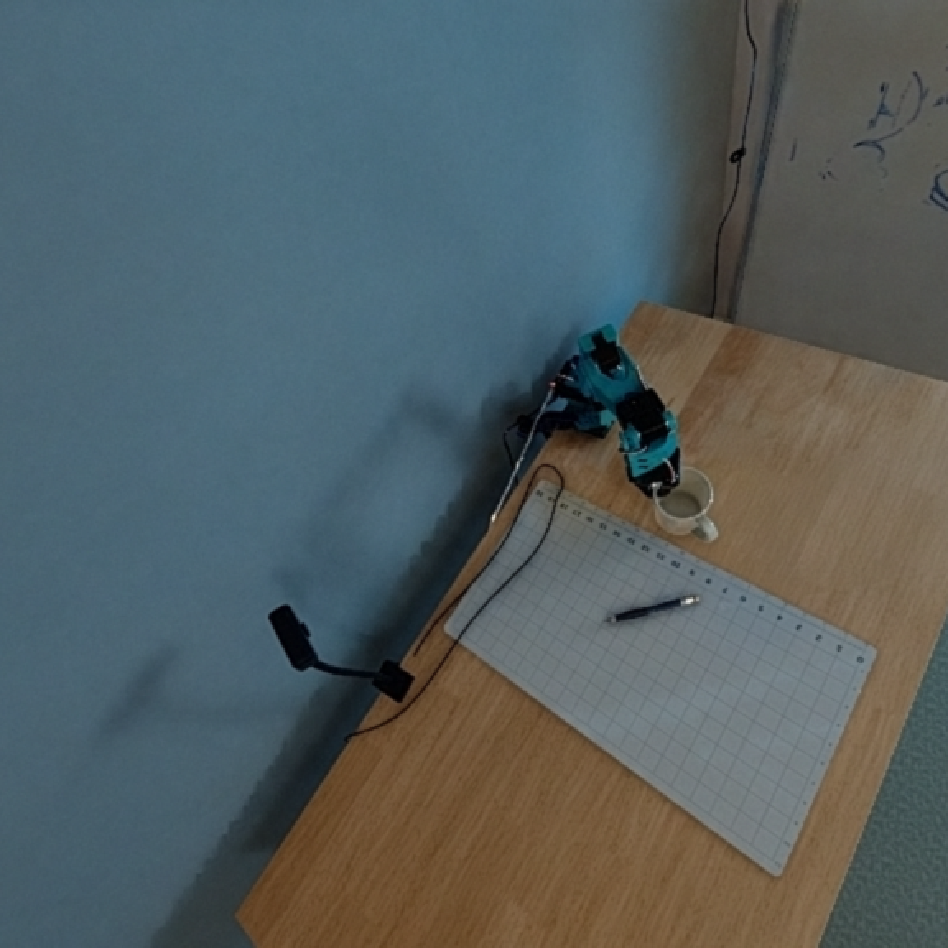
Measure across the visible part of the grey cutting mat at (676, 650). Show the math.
Physical size ≈ 30.4 cm
Endpoints: (609, 753), (728, 573)
Apparent size = √((728 - 609)² + (753 - 573)²) = 216 px
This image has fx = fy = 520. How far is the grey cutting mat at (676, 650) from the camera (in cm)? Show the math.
Distance from the camera = focal length · physical size / apparent size = 520 · 30.4 / 216 = 73.2 cm
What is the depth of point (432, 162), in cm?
63.7
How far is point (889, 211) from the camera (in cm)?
128.2
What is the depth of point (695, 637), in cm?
73.5
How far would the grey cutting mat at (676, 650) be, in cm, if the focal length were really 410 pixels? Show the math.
Distance from the camera = focal length · physical size / apparent size = 410 · 30.4 / 216 = 57.7 cm
